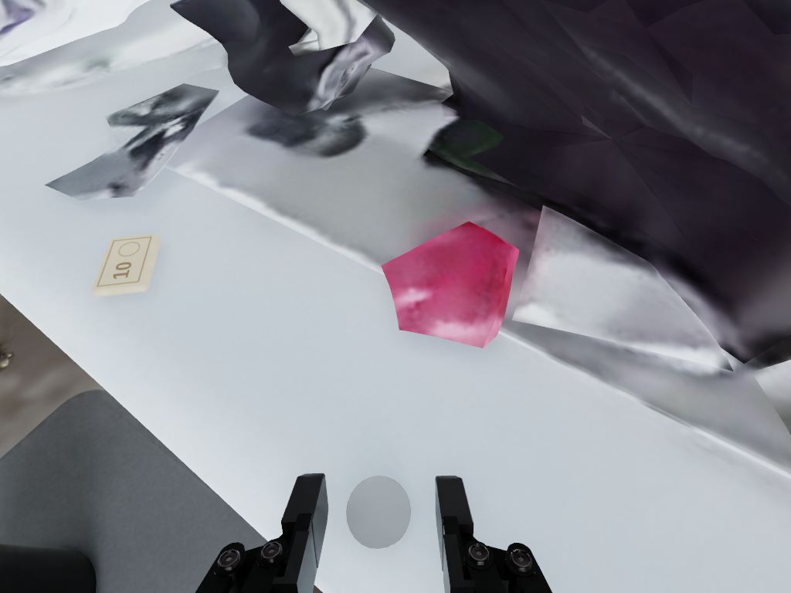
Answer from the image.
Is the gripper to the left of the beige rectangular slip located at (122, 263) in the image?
no

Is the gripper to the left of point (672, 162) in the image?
yes

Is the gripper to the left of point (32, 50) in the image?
no

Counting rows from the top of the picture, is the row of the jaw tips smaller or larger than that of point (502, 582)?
smaller

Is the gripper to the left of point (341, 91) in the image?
no

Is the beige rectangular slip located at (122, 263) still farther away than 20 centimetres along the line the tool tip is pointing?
no

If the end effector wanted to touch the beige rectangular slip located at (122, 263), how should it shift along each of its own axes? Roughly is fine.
left 14 centimetres, up 6 centimetres and forward 9 centimetres

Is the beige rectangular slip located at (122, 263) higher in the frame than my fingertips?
yes

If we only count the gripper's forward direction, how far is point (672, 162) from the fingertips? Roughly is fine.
11 centimetres

